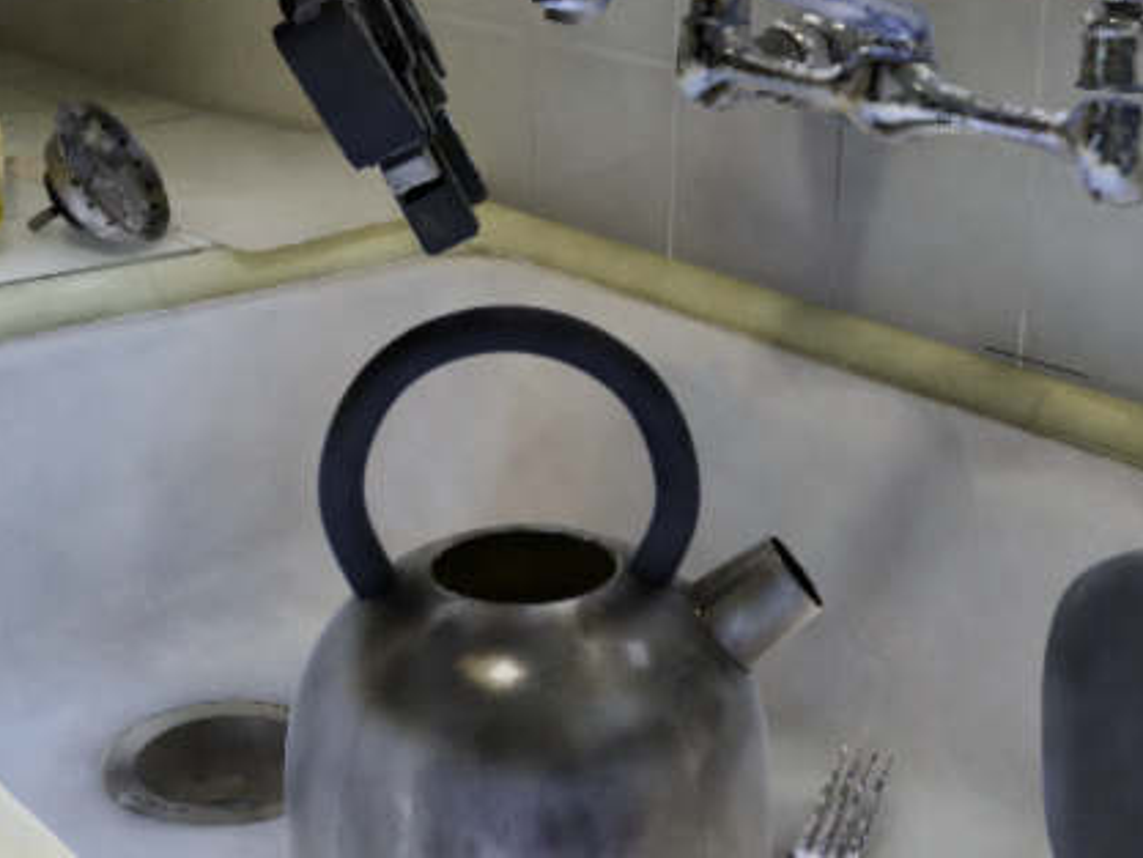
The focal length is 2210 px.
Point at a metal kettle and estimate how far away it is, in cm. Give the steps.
Position in the image: (442, 725)
Edge pixels: (346, 581), (811, 581)
Size in pixels = 811 - 346 = 465 px
Physical size: about 18.1 cm
Distance = focal length * physical size / size in pixels = 2210 * 18.1 / 465 = 86.0 cm
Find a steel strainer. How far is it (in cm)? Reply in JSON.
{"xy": [135, 201], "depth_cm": 113.9}
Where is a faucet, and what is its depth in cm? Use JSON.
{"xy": [1108, 138], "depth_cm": 75.6}
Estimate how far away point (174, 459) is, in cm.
107.3
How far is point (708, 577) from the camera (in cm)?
84.6
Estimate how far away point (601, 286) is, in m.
1.111
